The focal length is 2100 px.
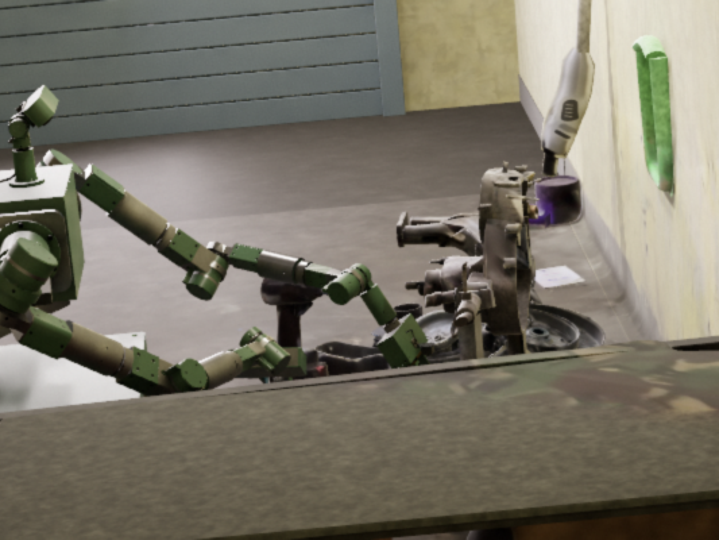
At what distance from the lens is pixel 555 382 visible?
326.2 cm

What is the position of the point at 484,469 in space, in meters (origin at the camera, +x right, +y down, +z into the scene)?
(0.175, 0.278, 2.934)

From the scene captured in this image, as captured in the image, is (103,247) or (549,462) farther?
(103,247)

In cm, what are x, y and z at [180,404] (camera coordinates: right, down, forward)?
(-28.3, 21.2, 331.9)

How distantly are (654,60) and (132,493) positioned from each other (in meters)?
1.693

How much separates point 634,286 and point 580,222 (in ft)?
2.922

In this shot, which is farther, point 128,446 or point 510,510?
point 128,446

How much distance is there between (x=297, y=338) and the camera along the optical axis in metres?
4.674

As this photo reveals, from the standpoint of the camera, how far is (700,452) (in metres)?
2.920

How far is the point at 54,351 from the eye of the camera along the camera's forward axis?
3.741 metres

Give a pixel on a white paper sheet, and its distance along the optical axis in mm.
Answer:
(556, 280), 5342 mm

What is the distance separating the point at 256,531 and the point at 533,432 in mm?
483

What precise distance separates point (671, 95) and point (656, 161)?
26.0cm

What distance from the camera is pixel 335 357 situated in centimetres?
470.6

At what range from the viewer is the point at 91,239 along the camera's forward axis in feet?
20.180

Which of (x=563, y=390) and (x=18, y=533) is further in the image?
(x=563, y=390)

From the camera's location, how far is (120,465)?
308.1cm

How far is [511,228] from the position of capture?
3.947 metres
